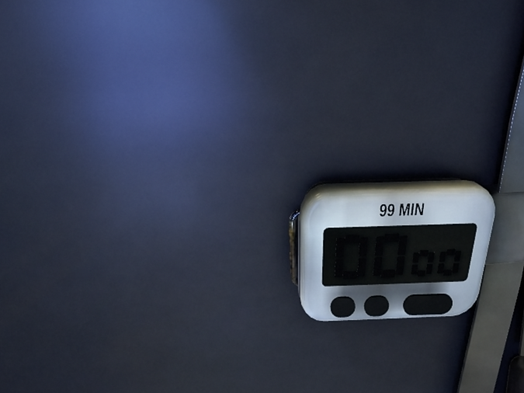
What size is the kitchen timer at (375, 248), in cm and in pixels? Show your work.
True size ≈ 8.4 cm
Edges: (290, 251), (488, 246)
Size in pixels = √((488 − 290)² + (251 − 246)²) = 198 px
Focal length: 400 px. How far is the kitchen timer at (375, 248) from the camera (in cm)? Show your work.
Distance from the camera = focal length × true size / size in pixels = 400 × 8.4 / 198 = 17.0 cm
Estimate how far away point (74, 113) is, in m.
0.16
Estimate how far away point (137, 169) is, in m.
0.17
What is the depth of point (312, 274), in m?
0.17
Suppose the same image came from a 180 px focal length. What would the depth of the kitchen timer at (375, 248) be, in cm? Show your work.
Distance from the camera = focal length × true size / size in pixels = 180 × 8.4 / 198 = 7.6 cm
